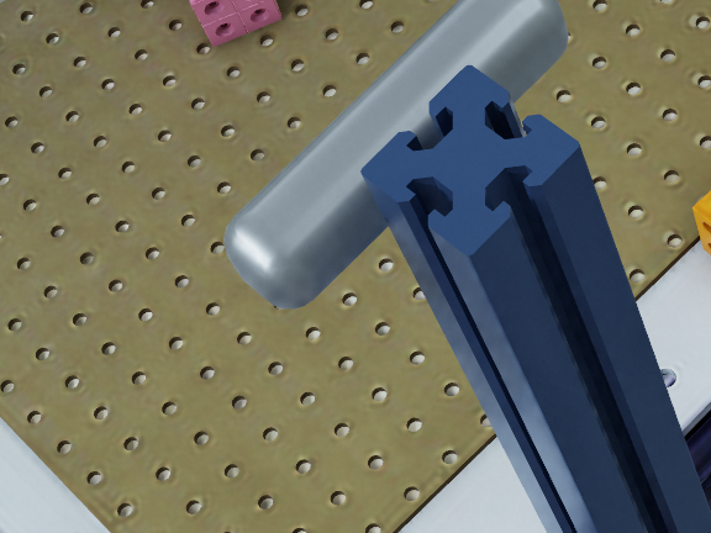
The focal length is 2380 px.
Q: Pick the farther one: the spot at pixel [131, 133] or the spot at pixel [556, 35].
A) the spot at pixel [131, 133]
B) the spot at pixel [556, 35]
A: A)
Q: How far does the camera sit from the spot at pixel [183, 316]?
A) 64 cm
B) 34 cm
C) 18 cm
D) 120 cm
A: D)
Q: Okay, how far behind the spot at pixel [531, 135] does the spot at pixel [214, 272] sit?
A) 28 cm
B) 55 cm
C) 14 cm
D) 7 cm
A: B)
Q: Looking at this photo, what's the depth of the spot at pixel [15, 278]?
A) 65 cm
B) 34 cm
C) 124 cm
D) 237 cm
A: C)
